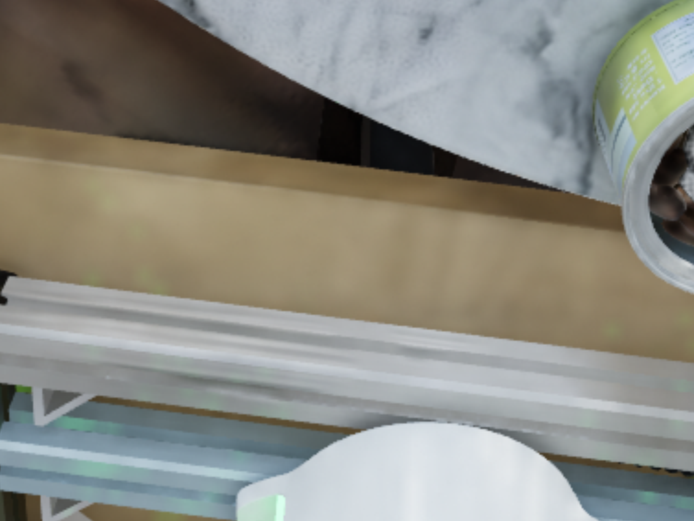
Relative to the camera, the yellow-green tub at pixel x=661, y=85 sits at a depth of thirty-one centimetres.
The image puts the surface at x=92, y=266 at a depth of forty-six centimetres.
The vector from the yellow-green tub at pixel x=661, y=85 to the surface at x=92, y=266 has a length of twenty-seven centimetres.
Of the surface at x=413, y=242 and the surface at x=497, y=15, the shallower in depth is the surface at x=497, y=15.
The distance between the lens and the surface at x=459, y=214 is forty-three centimetres.
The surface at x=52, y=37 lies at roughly one hundred sixteen centimetres from the camera.
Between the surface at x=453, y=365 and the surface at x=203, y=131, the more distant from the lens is the surface at x=203, y=131.
